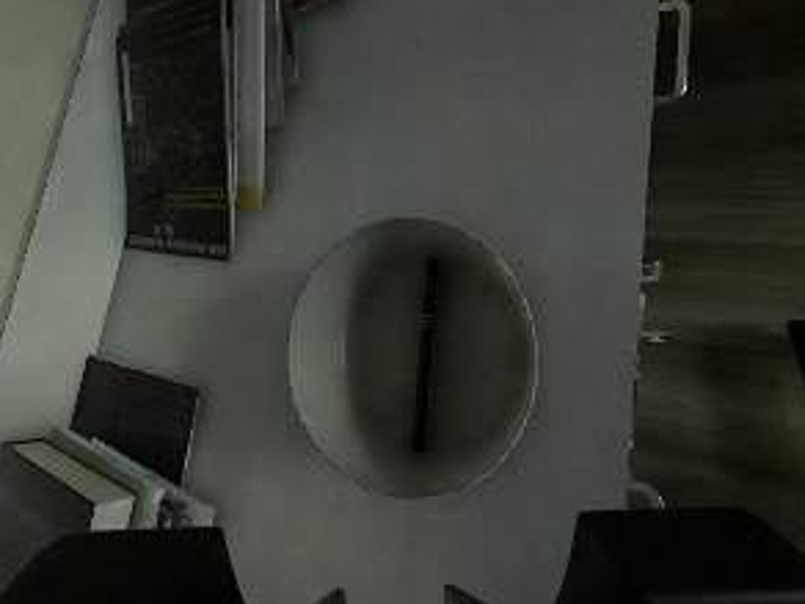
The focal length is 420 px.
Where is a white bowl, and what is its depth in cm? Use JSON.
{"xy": [357, 398], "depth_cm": 32.2}
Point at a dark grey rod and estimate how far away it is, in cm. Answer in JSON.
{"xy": [420, 426], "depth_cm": 28.4}
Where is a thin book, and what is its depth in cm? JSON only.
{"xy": [67, 437], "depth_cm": 45.4}
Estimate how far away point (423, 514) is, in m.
0.296
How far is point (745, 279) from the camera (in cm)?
89.8
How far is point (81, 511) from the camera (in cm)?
35.2
